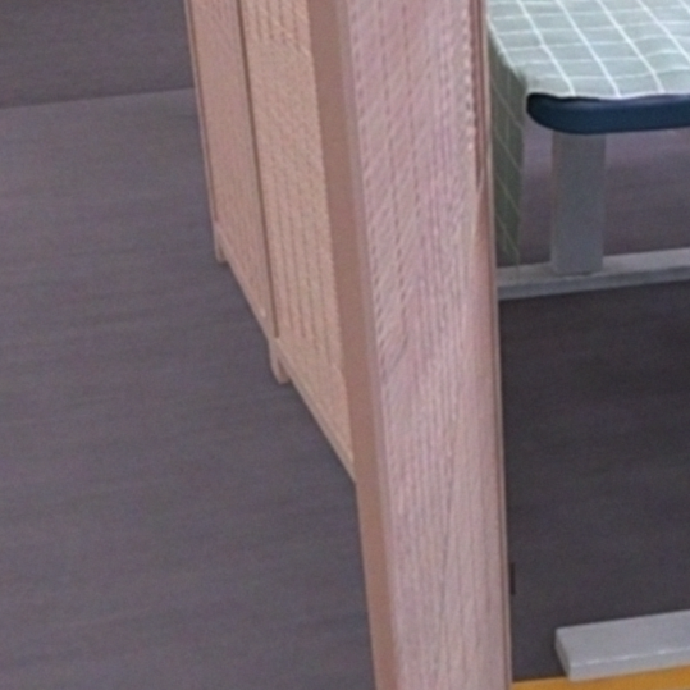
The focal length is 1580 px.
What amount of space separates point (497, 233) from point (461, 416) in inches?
11.33

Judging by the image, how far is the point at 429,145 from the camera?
1.095 m

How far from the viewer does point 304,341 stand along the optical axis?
2.282 metres

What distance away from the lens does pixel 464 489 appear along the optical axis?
1286mm

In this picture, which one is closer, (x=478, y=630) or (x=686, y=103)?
(x=686, y=103)

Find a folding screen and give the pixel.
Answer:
[397, 129]

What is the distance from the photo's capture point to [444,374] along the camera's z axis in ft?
3.876

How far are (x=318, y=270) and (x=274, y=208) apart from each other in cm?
21.4

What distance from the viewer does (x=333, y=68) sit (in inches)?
33.10

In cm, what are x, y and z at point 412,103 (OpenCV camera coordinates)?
(4.4, -15.6, 103.6)

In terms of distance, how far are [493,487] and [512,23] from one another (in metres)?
0.433

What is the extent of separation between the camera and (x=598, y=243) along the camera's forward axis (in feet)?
8.812

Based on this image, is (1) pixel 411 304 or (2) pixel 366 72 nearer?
(2) pixel 366 72

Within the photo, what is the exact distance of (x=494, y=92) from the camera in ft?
4.782

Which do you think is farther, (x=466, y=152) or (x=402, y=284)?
(x=466, y=152)

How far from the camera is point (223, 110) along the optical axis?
2.553 meters

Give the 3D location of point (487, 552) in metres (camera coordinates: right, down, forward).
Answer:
(0.129, 0.188, 1.429)

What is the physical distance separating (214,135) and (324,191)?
76.5cm
